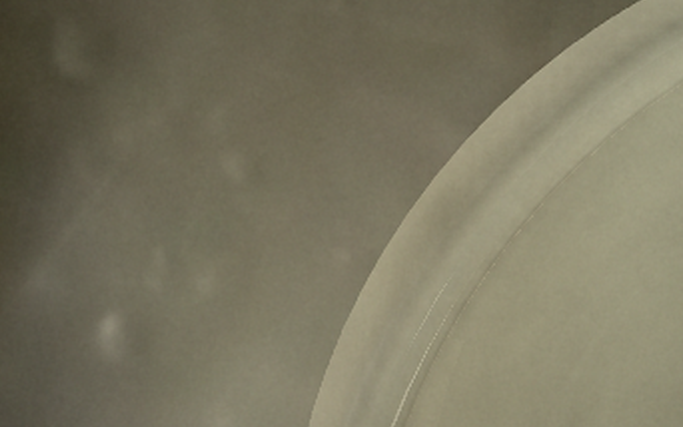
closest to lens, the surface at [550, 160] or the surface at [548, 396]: surface at [550, 160]
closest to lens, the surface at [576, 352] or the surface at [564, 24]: surface at [576, 352]
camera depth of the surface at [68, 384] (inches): 8.8
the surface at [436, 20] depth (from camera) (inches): 8.8
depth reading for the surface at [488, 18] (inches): 8.8
